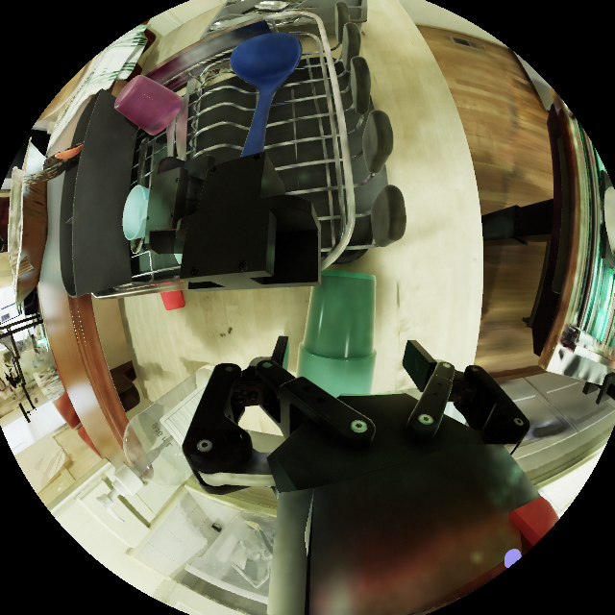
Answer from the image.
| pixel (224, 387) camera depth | 9 centimetres. |
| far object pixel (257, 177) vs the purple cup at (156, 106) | The purple cup at (156, 106). |
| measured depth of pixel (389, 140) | 11 centimetres. |
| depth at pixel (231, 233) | 12 centimetres. |
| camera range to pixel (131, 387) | 31 centimetres. |
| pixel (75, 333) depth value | 20 centimetres. |
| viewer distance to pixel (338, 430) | 7 centimetres. |
